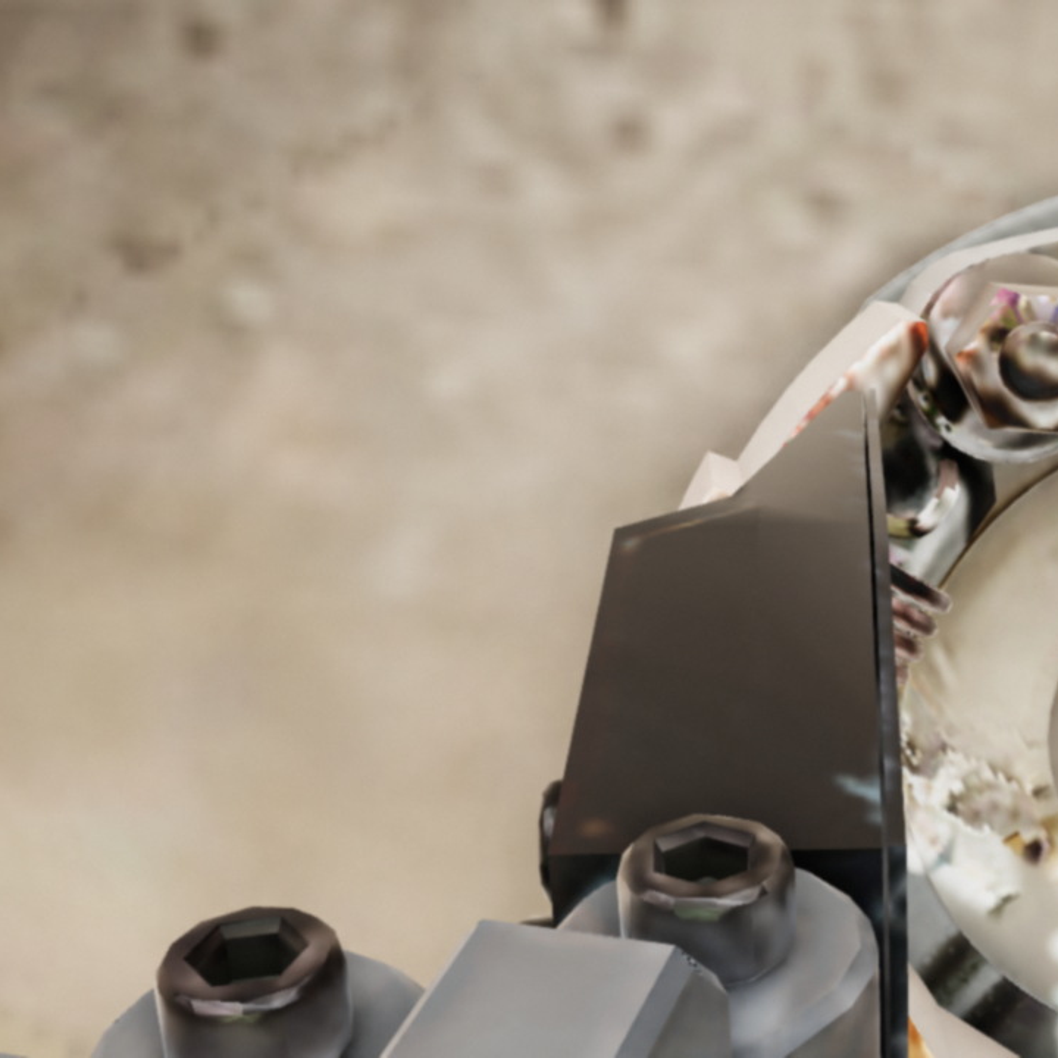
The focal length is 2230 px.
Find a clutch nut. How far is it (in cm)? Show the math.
Location: (998, 368)
Edges: (1020, 252), (1020, 451)
Apparent size = 451 - 252 = 199 px
Physical size ≈ 1.5 cm
Depth = focal length · physical size / apparent size = 2230 · 1.5 / 199 = 16.8 cm
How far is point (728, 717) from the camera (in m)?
0.08
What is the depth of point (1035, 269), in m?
0.16
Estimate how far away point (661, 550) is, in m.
0.10
